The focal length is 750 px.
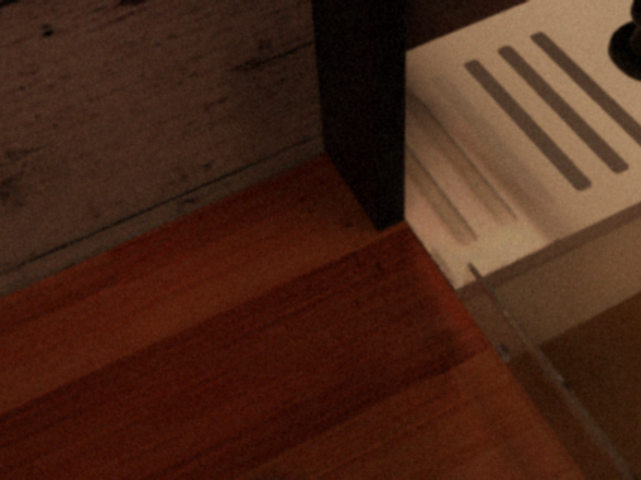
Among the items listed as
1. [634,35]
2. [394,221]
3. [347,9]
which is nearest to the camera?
[347,9]

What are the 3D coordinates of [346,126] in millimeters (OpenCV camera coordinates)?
(10, -43, 281)

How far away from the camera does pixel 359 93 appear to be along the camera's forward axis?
25.3 cm

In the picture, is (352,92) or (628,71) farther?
(628,71)

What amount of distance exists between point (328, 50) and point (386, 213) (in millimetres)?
67

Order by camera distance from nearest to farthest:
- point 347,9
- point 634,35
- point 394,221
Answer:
1. point 347,9
2. point 394,221
3. point 634,35

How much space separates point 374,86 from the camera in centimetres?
23.9

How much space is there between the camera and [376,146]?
10.25 inches

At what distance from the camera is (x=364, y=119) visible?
0.851 feet

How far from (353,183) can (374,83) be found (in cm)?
7.1

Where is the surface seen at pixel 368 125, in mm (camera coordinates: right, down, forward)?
(16, -39, 258)

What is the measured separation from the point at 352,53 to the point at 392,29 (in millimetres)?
23

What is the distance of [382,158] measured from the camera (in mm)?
266

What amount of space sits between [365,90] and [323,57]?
3.4cm

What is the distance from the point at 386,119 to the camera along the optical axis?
9.94 inches

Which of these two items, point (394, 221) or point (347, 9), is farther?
point (394, 221)

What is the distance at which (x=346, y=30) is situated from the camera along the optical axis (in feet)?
0.791

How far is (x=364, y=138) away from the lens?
0.879 feet

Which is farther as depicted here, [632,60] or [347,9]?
[632,60]

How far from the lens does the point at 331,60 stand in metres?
0.266

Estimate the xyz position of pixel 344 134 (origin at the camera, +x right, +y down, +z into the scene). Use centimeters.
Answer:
(0.9, -4.1, 28.7)

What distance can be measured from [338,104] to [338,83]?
1.1 cm

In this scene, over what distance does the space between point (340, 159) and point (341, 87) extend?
45mm
